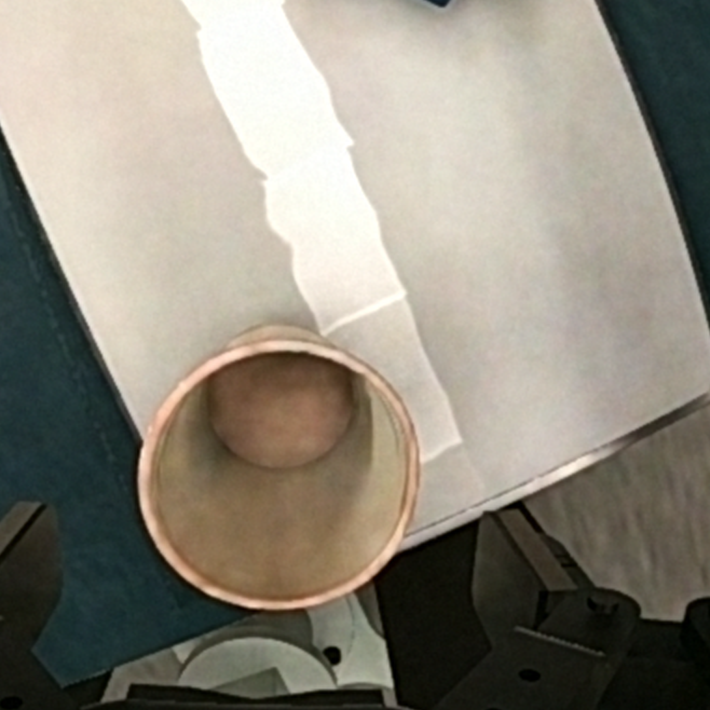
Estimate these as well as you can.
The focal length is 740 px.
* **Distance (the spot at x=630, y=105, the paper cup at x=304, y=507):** 189 mm
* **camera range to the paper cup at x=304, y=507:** 236 mm
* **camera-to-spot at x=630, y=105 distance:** 256 mm
